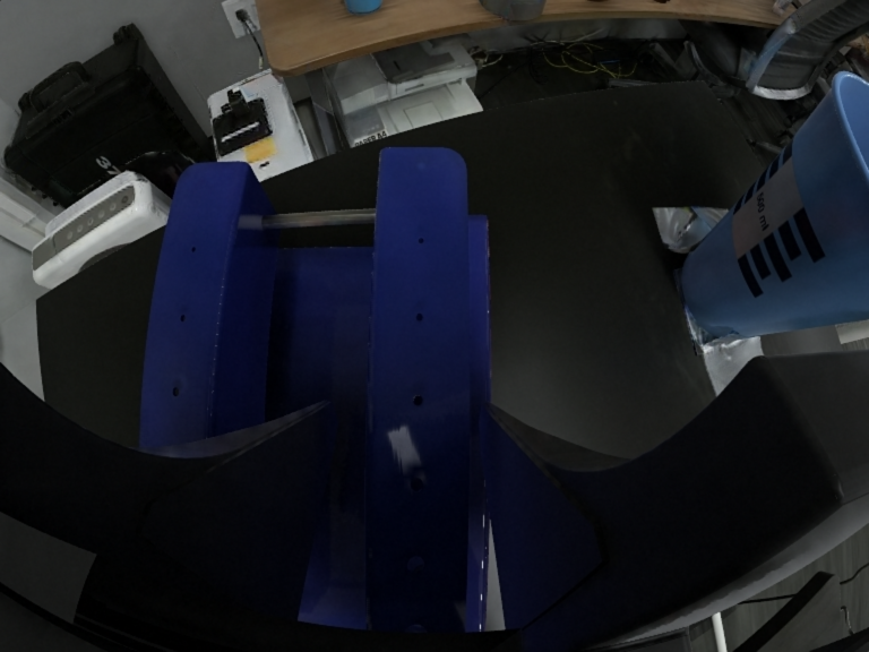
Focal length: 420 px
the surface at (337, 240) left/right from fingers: Left 3.8cm
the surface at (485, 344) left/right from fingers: Right 2.7cm
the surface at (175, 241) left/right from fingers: Left 7.1cm
